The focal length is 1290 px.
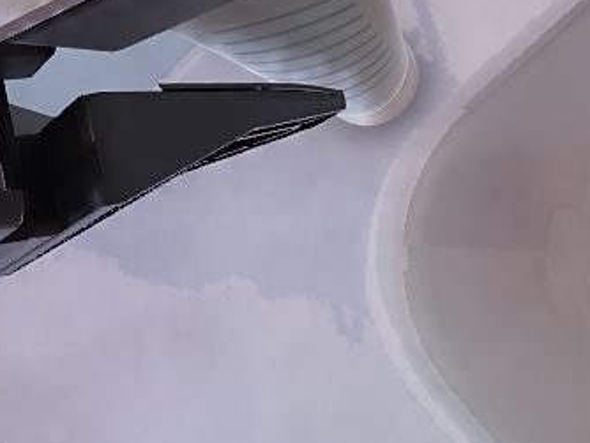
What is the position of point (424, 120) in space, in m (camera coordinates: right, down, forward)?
(0.038, -0.030, 0.380)

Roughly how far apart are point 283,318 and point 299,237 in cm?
2.5

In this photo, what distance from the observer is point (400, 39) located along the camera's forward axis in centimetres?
33.2

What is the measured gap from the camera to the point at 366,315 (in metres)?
0.38

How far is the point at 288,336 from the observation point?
1.268 ft

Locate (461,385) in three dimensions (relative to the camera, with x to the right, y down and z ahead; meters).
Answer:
(0.049, 0.048, 0.381)

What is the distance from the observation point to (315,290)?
38.5cm

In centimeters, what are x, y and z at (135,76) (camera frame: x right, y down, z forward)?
(-14.7, -13.3, 117.5)

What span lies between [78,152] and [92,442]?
0.19m

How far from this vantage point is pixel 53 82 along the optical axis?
119.6 centimetres

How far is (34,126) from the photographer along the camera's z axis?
59.9 cm

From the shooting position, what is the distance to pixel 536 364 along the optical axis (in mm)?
422

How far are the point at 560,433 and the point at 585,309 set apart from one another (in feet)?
0.20

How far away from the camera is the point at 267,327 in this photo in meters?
0.39

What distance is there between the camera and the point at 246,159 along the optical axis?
39.3 centimetres
